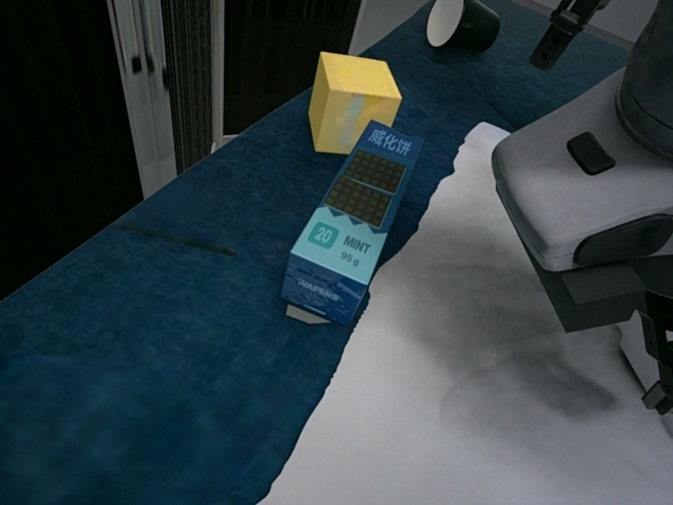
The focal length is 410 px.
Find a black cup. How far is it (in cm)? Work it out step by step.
Location: (480, 35)
Opposite edges: (426, 21), (499, 28)
Span in the image = sqrt((499 - 426)^2 + (28 - 21)^2) = 73 px
Physical span ≈ 11.6 cm
Distance = focal length * physical span / span in the image = 410 * 11.6 / 73 = 65.2 cm
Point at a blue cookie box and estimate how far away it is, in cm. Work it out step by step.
Location: (317, 282)
Opposite edges: (318, 204), (387, 234)
Span in the image = sqrt((387 - 318)^2 + (234 - 204)^2) = 75 px
Physical span ≈ 5.3 cm
Distance = focal length * physical span / span in the image = 410 * 5.3 / 75 = 29.0 cm
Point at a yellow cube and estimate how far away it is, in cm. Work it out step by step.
Location: (338, 98)
Opposite edges: (347, 153), (363, 57)
Span in the image = sqrt((363 - 347)^2 + (153 - 57)^2) = 97 px
Physical span ≈ 9.7 cm
Distance = focal length * physical span / span in the image = 410 * 9.7 / 97 = 41.0 cm
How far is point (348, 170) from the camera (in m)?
0.327
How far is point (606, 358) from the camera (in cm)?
33.1
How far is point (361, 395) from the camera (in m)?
0.258
